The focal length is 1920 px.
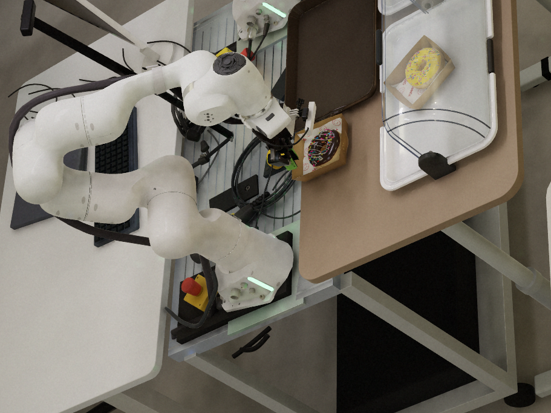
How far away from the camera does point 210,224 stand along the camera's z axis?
4.29 meters

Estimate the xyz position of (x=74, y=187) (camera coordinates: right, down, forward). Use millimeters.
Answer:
(-440, -41, 4191)

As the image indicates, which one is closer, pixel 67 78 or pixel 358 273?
pixel 358 273

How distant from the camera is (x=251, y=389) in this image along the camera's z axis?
4.75 metres

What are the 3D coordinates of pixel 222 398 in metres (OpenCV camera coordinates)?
(-0.157, 0.567, 5.654)

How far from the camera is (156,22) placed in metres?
5.28

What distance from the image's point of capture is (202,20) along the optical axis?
5.21m

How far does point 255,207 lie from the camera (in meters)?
4.63

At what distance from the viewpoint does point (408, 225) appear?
13.323ft

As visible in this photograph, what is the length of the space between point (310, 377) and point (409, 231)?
1.46 meters

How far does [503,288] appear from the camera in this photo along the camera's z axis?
4.88m

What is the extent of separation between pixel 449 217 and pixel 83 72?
68.77 inches

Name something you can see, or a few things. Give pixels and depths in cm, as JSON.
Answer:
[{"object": "white tray", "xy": [430, 93], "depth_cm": 394.7}, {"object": "monitor", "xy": [79, 8], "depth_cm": 489.5}, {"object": "cable", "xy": [173, 314], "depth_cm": 464.8}, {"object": "brown cardboard box", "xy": [335, 164], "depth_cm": 428.9}]

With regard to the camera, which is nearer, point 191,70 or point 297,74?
point 191,70

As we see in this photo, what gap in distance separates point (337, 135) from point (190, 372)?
5.537ft

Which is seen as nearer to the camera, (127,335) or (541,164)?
(127,335)

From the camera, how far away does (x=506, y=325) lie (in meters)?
4.82

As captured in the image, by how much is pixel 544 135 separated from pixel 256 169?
922 mm
